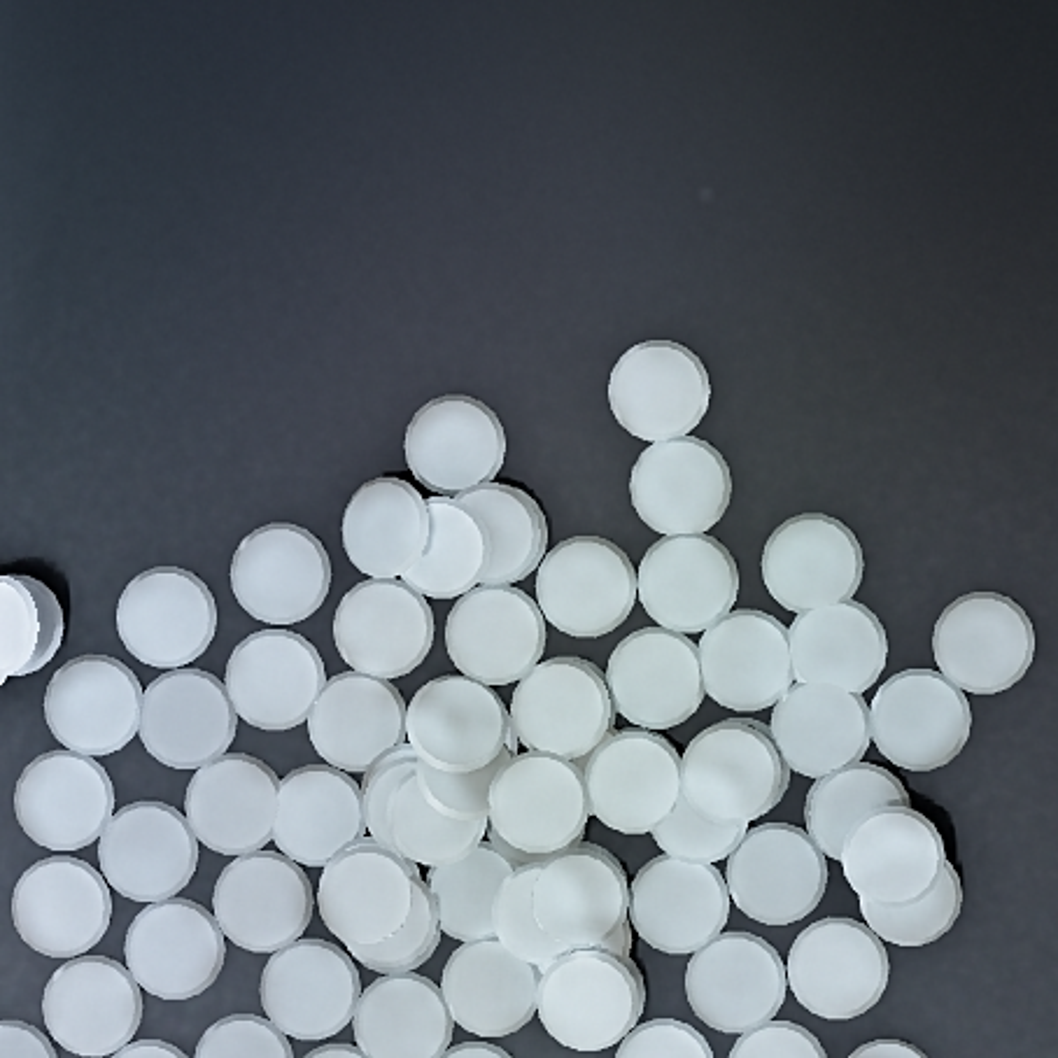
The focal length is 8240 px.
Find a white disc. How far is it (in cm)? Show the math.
Location: (175, 942)
Opposite edges: (139, 913), (209, 983)
Size in pixels = sqrt((209 - 139)**2 + (983 - 913)**2) = 99 px
Real size ~ 1.5 cm
Distance from the camera = focal length * real size / size in pixels = 8240 * 1.5 / 99 = 124.8 cm
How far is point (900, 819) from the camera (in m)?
1.272
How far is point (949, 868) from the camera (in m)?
1.275
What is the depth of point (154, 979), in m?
1.287
